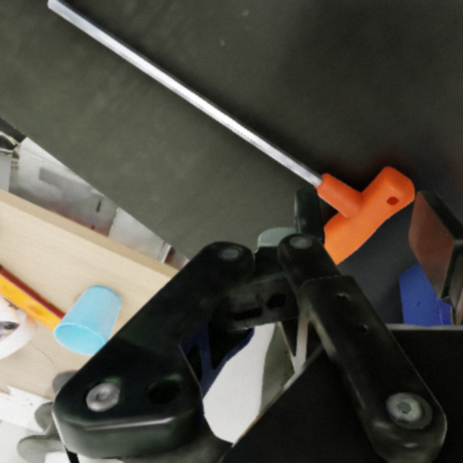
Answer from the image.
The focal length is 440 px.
Projected onto the approach axis, the distance from the fingertips to the spot at pixel (212, 145) comes to 6.4 cm.
Taken left-right from the claw, the spot at pixel (408, 182) is located 3.0 cm to the right.
The remaining forward travel before the fingers are even with the spot at pixel (427, 70) is 4.4 cm.
To point right at the spot at pixel (212, 145), I need to shift 6.3 cm to the left and 0.5 cm up.
The off-center distance of the spot at pixel (427, 70) from the gripper centerline is 3.0 cm to the right.
The TCP, moving up or down in the tool frame to center on the spot at pixel (427, 70), needs to go 4.3 cm up.
The forward distance from the fingertips along the gripper's axis to the spot at pixel (408, 182) is 4.6 cm.
